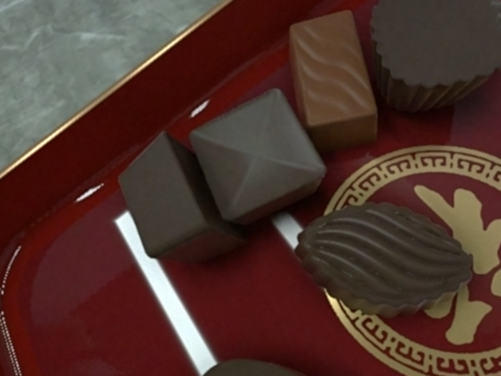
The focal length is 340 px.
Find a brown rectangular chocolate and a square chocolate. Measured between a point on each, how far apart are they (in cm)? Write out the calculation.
Brown rectangular chocolate: pixel (328, 52), depth ≈ 8.7 cm
Square chocolate: pixel (257, 176), depth ≈ 8.1 cm
Offset in the image plane ≈ 3.8 cm
Depth offset = 8.7 - 8.1 = 0.6 cm
Distance = √(offset in the image plane² + depth offset²) = √(3.8² + 0.6²) = 3.8 cm
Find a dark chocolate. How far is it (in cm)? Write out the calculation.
Location: (400, 246)
Edges: (317, 217), (446, 301)
Apparent span = √((446 - 317)² + (301 - 217)²) = 154 px
Real span ≈ 3.3 cm
Depth = focal length · real span / apparent span = 340 · 3.3 / 154 = 7.3 cm
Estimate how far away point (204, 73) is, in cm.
10.3
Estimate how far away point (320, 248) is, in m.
0.07
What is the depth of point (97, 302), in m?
0.10
